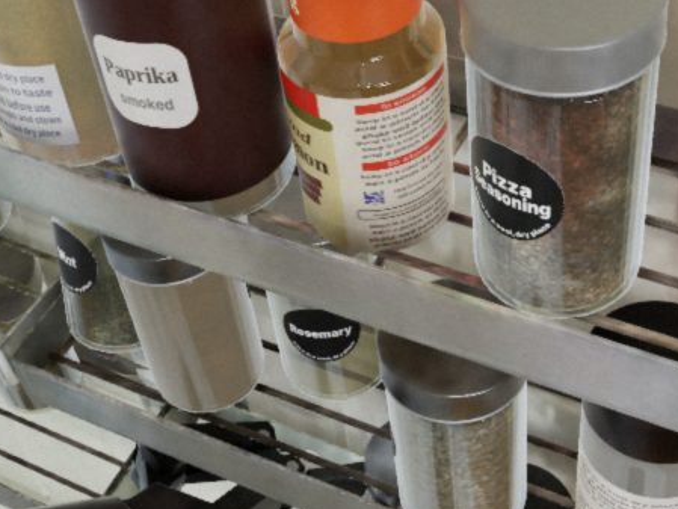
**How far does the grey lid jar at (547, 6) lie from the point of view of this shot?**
0.256 m

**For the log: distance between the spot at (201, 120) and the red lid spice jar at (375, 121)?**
0.048 m

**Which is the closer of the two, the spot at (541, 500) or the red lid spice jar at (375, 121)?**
the red lid spice jar at (375, 121)

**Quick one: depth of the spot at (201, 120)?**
0.320 m

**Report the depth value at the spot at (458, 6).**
0.351 m

